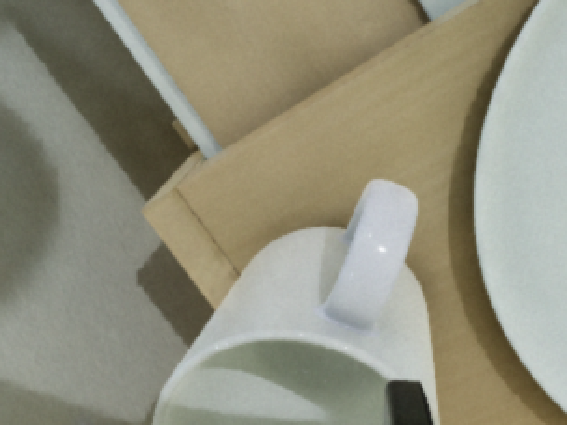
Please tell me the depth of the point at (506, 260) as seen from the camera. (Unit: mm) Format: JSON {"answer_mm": 296}
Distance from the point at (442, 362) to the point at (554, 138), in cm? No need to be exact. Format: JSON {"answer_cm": 11}
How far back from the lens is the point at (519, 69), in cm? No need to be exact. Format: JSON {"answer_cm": 26}
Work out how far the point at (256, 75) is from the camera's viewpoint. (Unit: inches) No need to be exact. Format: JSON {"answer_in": 13}
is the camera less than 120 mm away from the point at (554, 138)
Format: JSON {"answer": false}
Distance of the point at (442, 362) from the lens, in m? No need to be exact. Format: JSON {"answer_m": 0.33}
